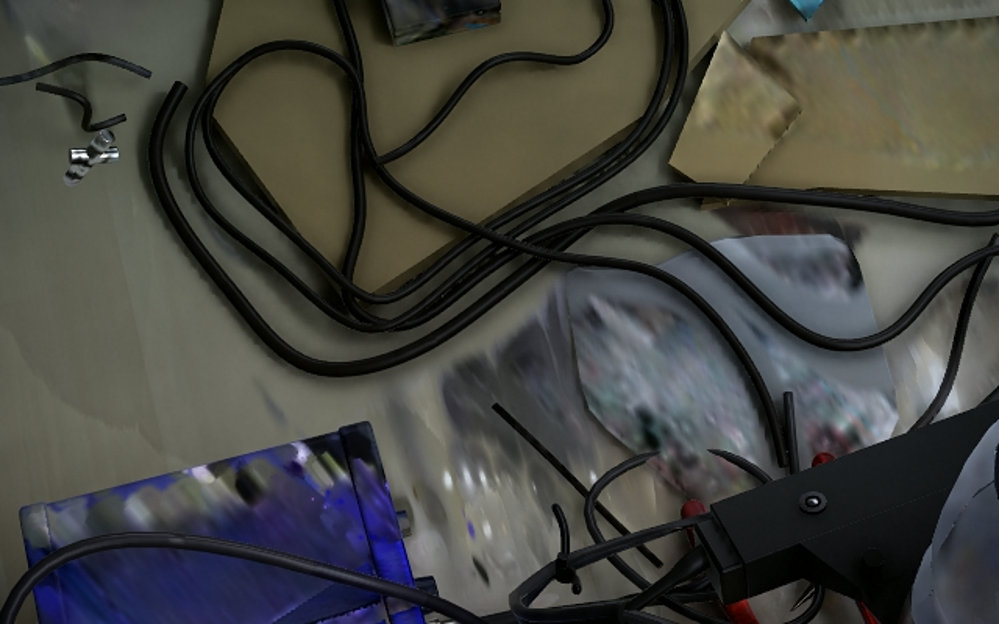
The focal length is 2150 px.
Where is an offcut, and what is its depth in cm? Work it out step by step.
Pixel: (729, 144)
Endpoints: (694, 101), (780, 137)
Size in pixels = sqrt((780 - 694)^2 + (137 - 101)^2) = 93 px
Physical size: about 5.0 cm
Distance = focal length * physical size / size in pixels = 2150 * 5.0 / 93 = 115.6 cm
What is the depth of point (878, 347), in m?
1.081
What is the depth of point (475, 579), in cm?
102.8
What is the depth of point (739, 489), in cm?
104.3
